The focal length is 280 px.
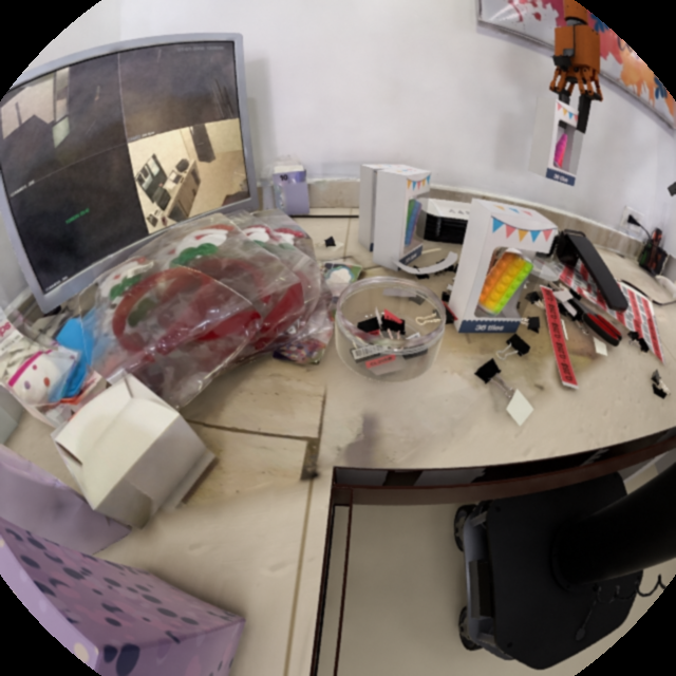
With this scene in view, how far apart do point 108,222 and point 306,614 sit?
0.488 meters

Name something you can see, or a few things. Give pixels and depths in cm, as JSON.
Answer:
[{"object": "small white carton", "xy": [136, 458], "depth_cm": 13.0}, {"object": "toy box", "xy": [561, 162], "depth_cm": 29.3}, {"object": "purple box", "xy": [192, 623], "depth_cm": 6.8}]

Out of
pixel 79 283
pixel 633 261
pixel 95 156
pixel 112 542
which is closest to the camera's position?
pixel 112 542

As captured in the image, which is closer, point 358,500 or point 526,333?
point 358,500

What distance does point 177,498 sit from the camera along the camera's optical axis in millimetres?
166

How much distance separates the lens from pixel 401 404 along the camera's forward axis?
232 mm

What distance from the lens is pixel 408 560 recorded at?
2.240 ft

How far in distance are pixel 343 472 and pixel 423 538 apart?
2.655ft

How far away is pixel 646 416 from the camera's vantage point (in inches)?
7.23

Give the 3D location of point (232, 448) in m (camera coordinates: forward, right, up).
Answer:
(0.201, -0.082, -0.087)

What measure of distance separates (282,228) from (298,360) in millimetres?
251

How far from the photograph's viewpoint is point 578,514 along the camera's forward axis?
0.387 metres

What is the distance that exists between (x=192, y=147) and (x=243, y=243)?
0.707ft

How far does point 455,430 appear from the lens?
8.25 inches

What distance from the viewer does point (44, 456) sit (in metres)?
0.164

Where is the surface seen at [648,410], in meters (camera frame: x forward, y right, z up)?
(0.189, 0.380, -0.089)

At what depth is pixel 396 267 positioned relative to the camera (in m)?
0.390
